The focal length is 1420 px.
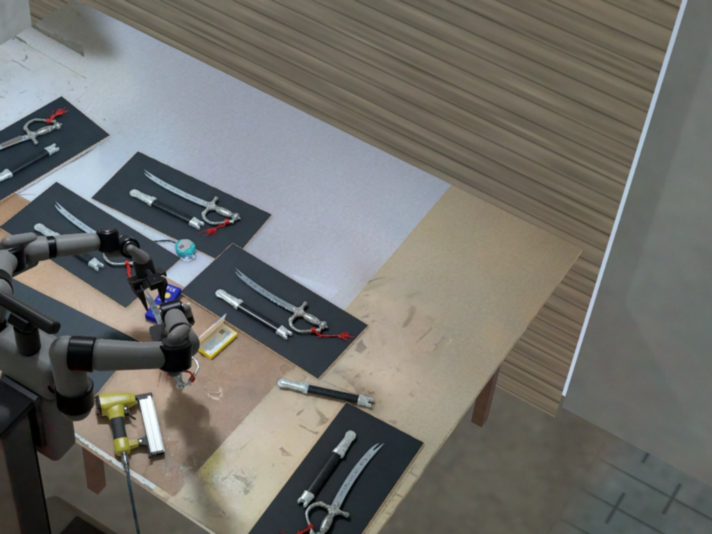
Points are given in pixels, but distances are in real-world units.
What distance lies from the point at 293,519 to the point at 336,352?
1.907 ft

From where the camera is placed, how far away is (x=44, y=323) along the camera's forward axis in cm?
345.3

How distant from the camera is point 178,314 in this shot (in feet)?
12.144

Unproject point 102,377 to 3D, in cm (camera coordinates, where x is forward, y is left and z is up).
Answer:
(409.1, 72.8, -31.7)

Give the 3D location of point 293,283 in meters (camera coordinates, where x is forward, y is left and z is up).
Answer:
(4.368, 0.193, -0.050)

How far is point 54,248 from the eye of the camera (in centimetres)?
390.6

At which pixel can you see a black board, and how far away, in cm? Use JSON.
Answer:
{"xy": [182, 195], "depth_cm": 456.5}

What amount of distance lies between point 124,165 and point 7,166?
1.234 ft

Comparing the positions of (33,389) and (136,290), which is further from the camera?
(136,290)

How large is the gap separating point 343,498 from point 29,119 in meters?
1.778

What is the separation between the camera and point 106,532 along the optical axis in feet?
14.904

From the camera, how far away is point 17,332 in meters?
3.492

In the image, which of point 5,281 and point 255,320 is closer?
point 5,281

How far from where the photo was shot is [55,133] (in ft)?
15.496

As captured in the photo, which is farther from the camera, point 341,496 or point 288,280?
point 288,280

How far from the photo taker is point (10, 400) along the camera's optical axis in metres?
3.610

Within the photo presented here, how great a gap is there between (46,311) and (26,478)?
24.53 inches

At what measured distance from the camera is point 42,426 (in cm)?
370.8

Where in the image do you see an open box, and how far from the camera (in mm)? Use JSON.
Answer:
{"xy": [213, 332], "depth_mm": 4212}

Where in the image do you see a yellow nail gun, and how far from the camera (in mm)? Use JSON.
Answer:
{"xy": [118, 407], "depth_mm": 3982}
